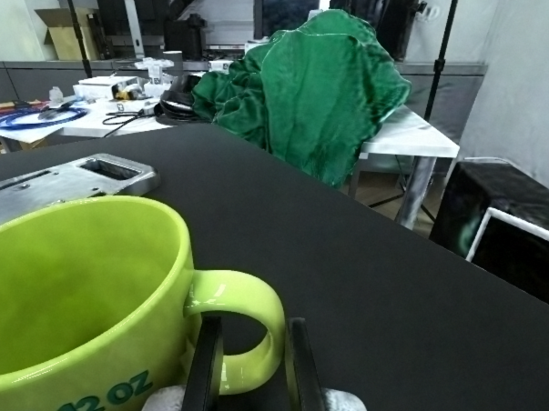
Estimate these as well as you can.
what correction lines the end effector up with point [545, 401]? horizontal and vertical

14.6 centimeters right, 5.4 centimeters down

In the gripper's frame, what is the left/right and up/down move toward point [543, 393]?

14.9 centimeters right, 5.4 centimeters down

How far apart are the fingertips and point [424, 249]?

about 19.5 centimeters

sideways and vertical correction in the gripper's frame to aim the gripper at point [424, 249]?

14.7 centimeters right, 3.2 centimeters down

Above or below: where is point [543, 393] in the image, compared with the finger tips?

below

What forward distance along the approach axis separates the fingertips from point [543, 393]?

about 1.6 centimeters

